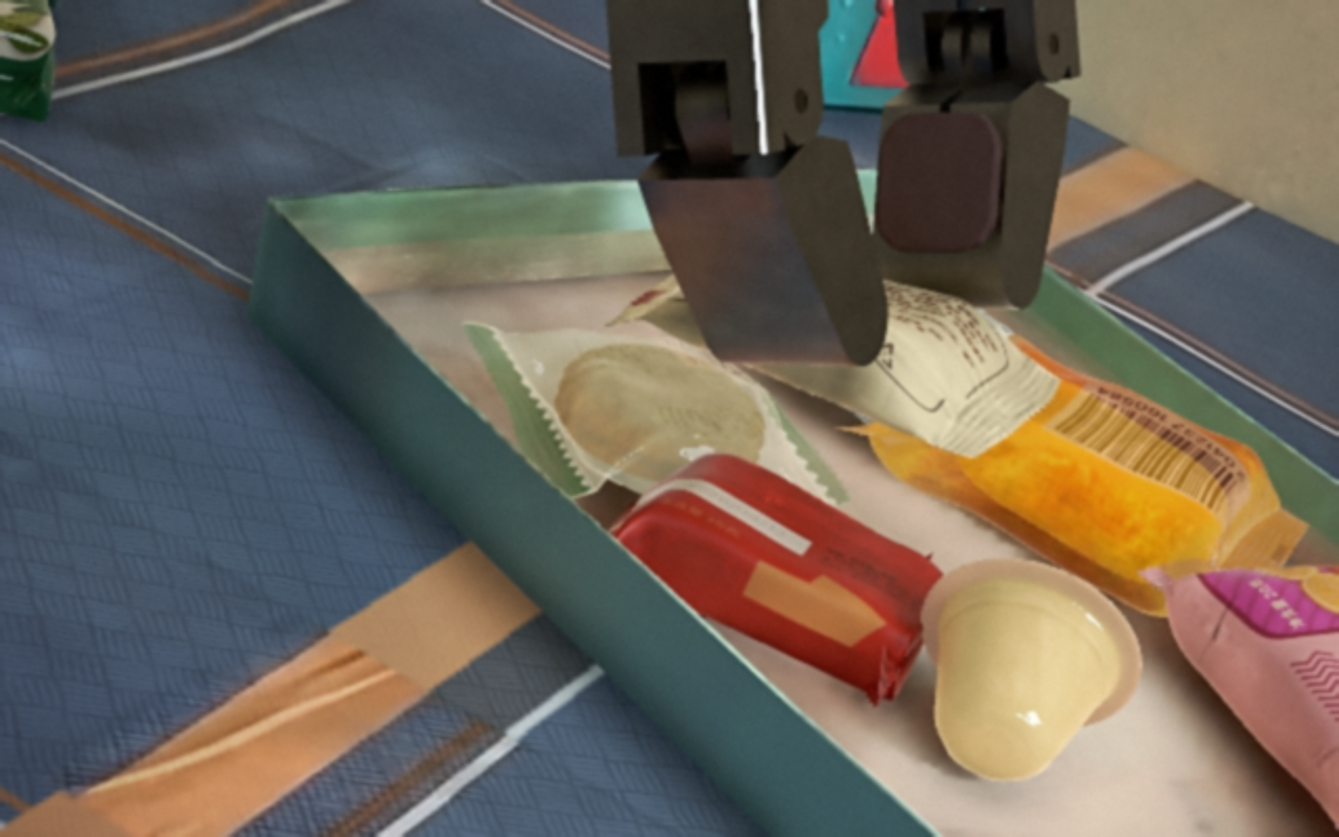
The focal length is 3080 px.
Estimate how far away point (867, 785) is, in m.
0.60
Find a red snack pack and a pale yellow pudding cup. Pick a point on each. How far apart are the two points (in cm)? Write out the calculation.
Red snack pack: pixel (831, 582), depth ≈ 68.7 cm
Pale yellow pudding cup: pixel (1055, 670), depth ≈ 65.9 cm
Offset across the image ≈ 5.0 cm
Depth offset = 68.7 − 65.9 = 2.8 cm
Total distance = √(offset across the image² + depth offset²) = √(5.0² + 2.8²) = 5.7 cm
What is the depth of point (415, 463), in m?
0.71
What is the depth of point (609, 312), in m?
0.82
